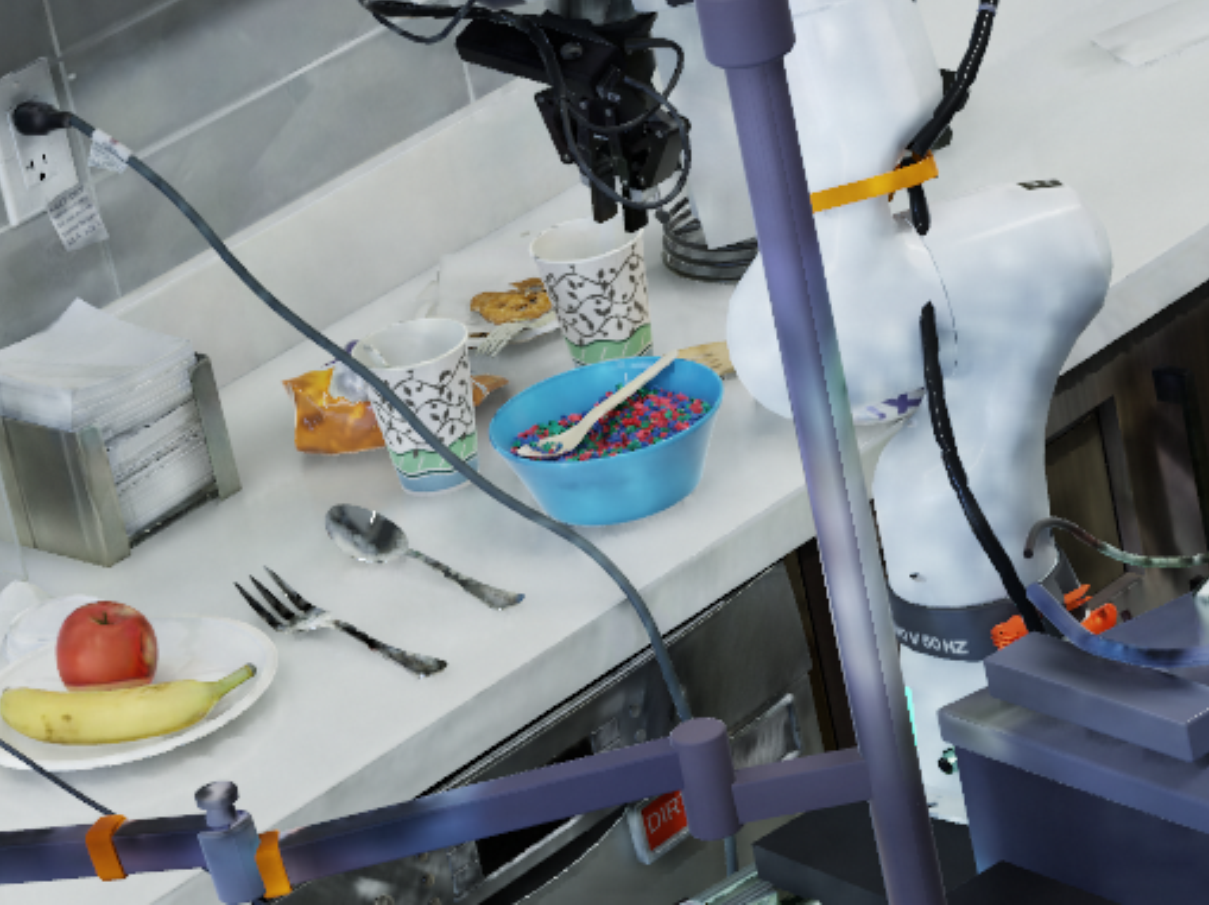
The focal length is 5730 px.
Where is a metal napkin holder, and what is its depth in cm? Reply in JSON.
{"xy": [46, 481], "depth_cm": 427.8}
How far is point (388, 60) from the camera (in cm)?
464.5
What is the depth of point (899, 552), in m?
3.68
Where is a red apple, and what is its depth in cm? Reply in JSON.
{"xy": [110, 644], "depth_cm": 400.1}
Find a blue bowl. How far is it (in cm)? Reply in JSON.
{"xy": [578, 488], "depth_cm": 413.2}
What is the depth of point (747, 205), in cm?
451.0
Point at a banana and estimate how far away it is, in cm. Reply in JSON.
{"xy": [124, 713], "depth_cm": 397.7}
